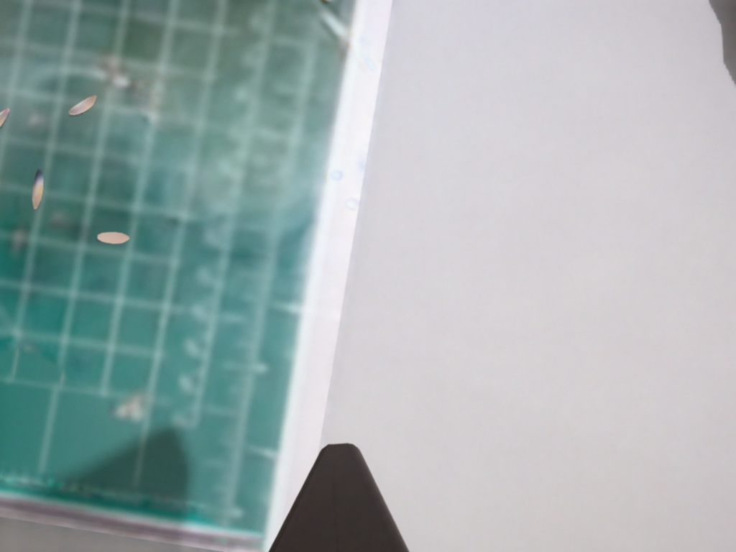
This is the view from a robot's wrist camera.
State the gripper-frame displacement from the fingertips to point (428, 52). No need to be exact. Answer: In the end effector's own frame, reaching point (428, 52) takes a move of 1 inch to the right, 1 inch up and 5 inches forward.
Is the gripper pointing at point (375, 412) tightly enough, meaning within 1 inch? Answer yes or no. Answer: no
Work out how the tool tip must move in its own frame to touch point (178, 133). No need to be exact. Answer: To land the fingertips on point (178, 133), translate the gripper 2 inches to the left, 0 inches up and 5 inches forward.
What's the forward offset of point (375, 412) from the fingertips along the tool axis? No need to be exact. Answer: The gripper's remaining advance to be level with point (375, 412) is 3 inches.
